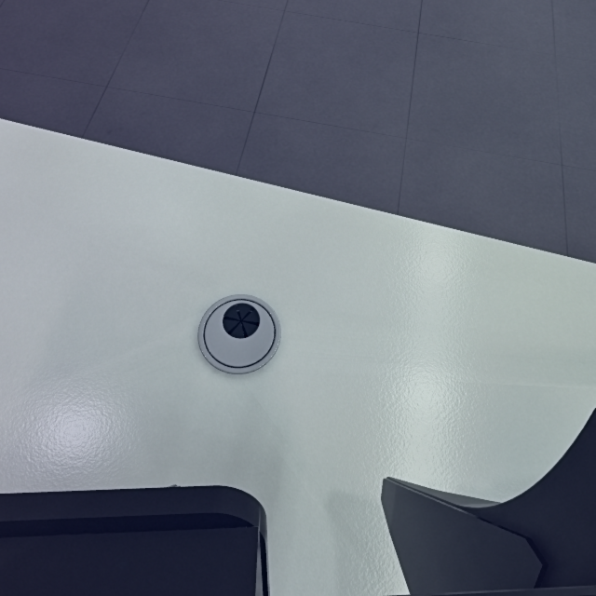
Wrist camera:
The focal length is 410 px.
The camera is separated from the spot at pixel (578, 357) by 30.1 centimetres.
The camera is separated from the spot at pixel (479, 424) by 28.1 centimetres.
The camera is separated from the spot at pixel (227, 274) by 31.5 centimetres.
The camera is separated from the spot at pixel (61, 279) by 30.9 centimetres.
The camera is separated from the spot at pixel (20, 115) by 130.1 centimetres.
The camera is separated from the spot at pixel (144, 216) by 33.1 centimetres.
